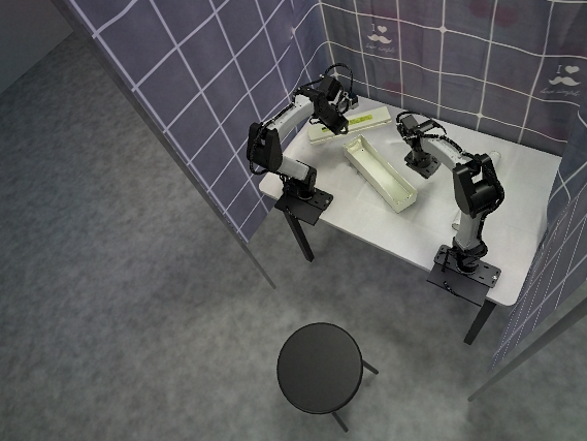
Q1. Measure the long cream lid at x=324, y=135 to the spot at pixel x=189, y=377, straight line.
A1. 4.5 ft

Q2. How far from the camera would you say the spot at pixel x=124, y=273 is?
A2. 8.2 ft

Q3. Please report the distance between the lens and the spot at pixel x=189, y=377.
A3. 6.9 ft

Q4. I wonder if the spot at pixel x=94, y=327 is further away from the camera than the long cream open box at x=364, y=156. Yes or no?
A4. Yes

